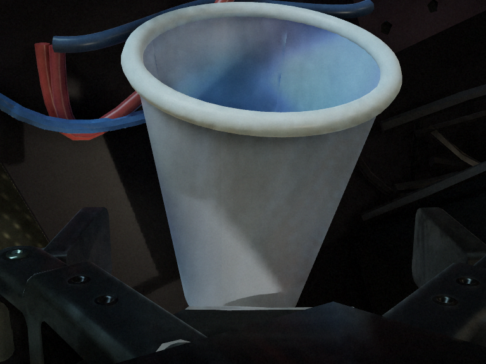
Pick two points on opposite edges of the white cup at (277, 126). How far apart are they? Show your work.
Actual size ≈ 9.9 cm
Edge pixels: (243, 1), (314, 261)
Size in the image = sqrt((314 - 243)^2 + (261 - 1)^2) = 270 px
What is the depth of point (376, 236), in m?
0.266
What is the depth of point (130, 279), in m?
0.245
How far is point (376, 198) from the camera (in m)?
0.281
